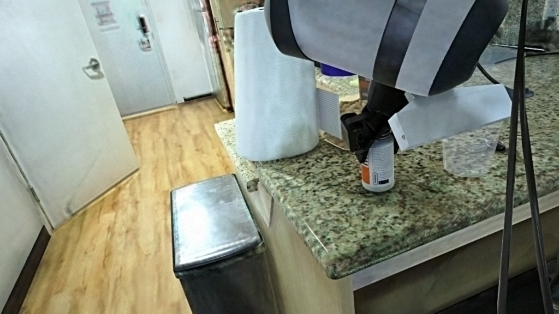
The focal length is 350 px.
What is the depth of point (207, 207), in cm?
115.6
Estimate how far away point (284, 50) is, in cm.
30.7
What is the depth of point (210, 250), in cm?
96.2
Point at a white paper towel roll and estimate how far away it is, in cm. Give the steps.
Pixel: (283, 86)
Edges: (234, 85), (316, 82)
Apparent size = sqrt((316 - 234)**2 + (85 - 82)**2) = 82 px
Real size ~ 16.1 cm
Depth = focal length * real size / apparent size = 350 * 16.1 / 82 = 68.7 cm
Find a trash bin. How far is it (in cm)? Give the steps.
Pixel: (219, 255)
Edges: (172, 258), (264, 241)
Apparent size = sqrt((264 - 172)**2 + (258 - 241)**2) = 94 px
Real size ~ 25.9 cm
Depth = focal length * real size / apparent size = 350 * 25.9 / 94 = 96.4 cm
